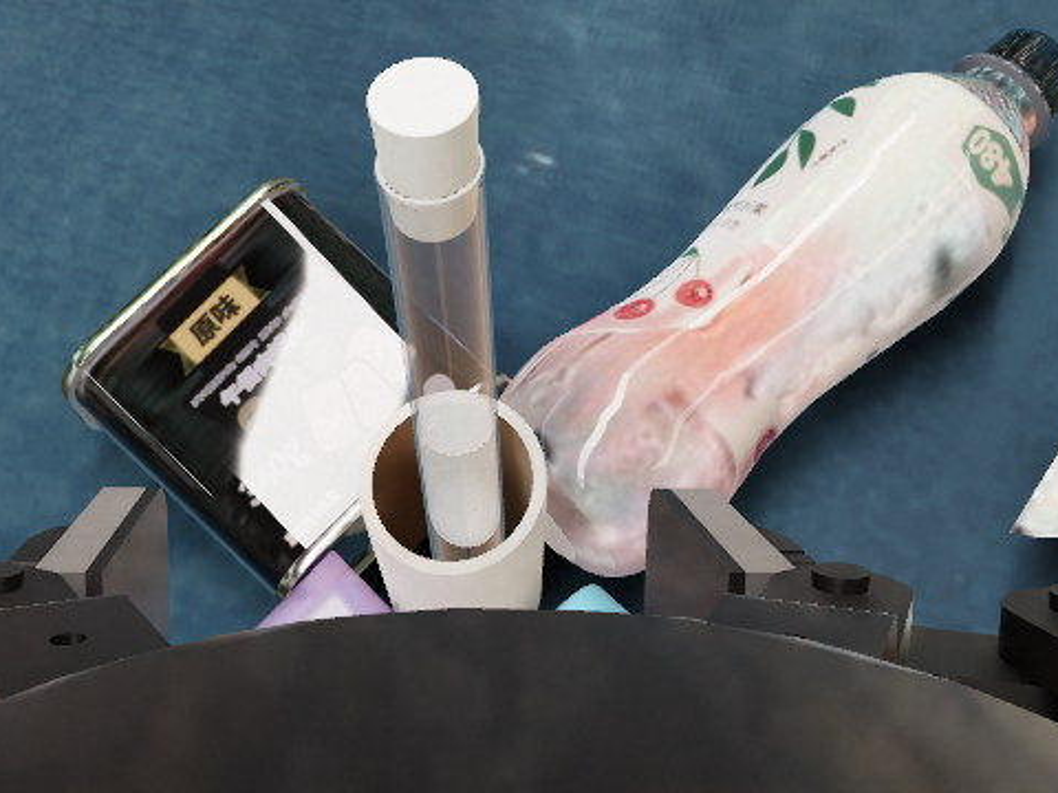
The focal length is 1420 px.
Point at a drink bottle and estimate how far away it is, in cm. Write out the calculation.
Pixel: (918, 212)
Opposite edges: (712, 220), (845, 376)
Size in pixels = sqrt((845 - 712)^2 + (376 - 220)^2) = 205 px
Real size: about 5.8 cm
Distance = focal length * real size / size in pixels = 1420 * 5.8 / 205 = 40.2 cm
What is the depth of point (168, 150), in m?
0.493
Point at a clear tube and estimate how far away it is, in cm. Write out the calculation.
Pixel: (461, 309)
Opposite edges: (403, 361), (493, 349)
Size in pixels = sqrt((493 - 403)^2 + (361 - 349)^2) = 91 px
Real size: about 1.9 cm
Distance = focal length * real size / size in pixels = 1420 * 1.9 / 91 = 29.6 cm
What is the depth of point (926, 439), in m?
0.433
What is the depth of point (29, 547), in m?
0.154
